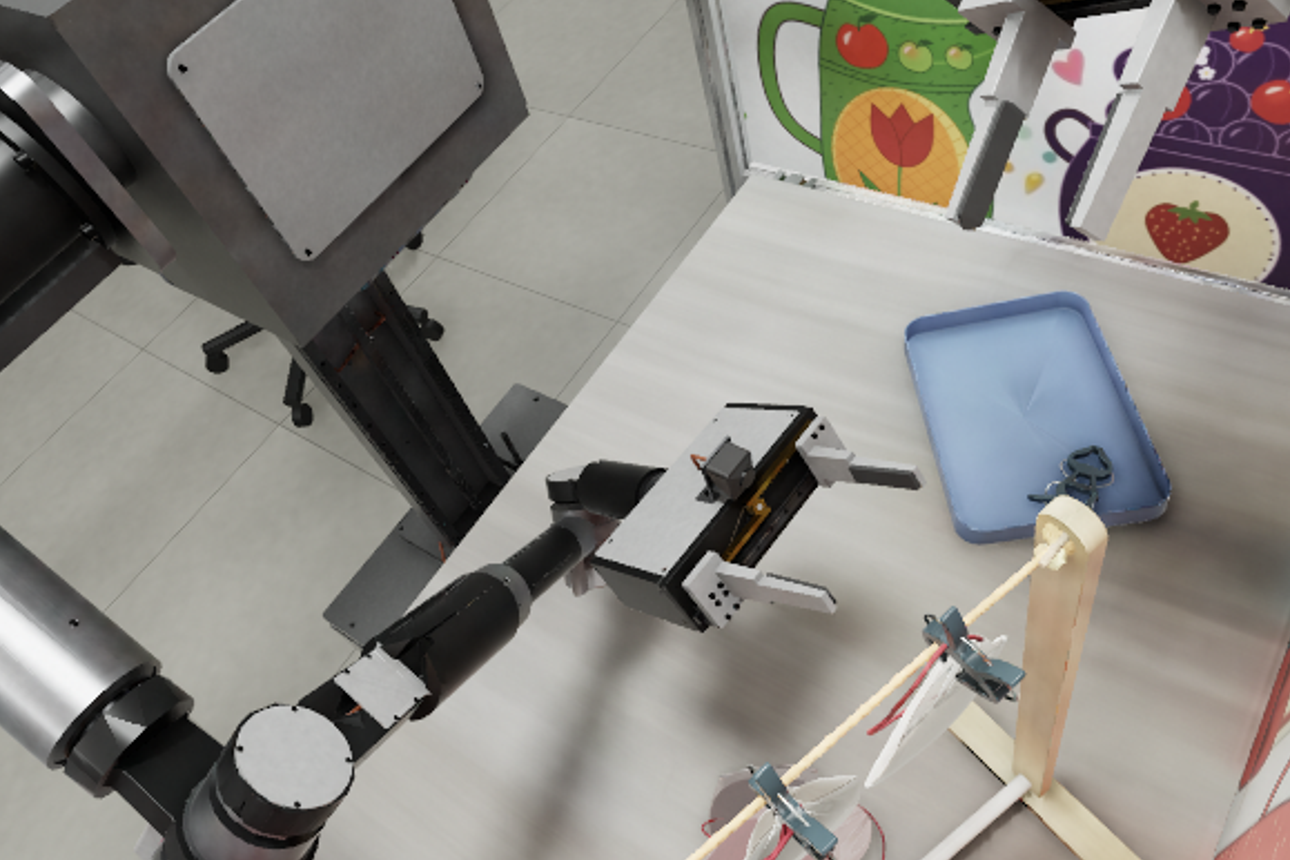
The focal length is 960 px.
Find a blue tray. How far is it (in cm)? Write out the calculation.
Location: (1057, 357)
Endpoints: (931, 447), (1129, 391)
Span in the image = sqrt((1129 - 931)**2 + (447 - 391)**2) = 206 px
Real span ~ 19.7 cm
Depth = focal length * real span / span in the image = 960 * 19.7 / 206 = 91.8 cm
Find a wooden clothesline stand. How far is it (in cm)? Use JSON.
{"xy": [1068, 555], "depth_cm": 41.6}
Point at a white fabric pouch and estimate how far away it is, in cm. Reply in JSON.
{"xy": [934, 696], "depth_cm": 40.8}
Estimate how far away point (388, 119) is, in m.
0.726
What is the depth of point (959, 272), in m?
1.086
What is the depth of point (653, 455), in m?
1.039
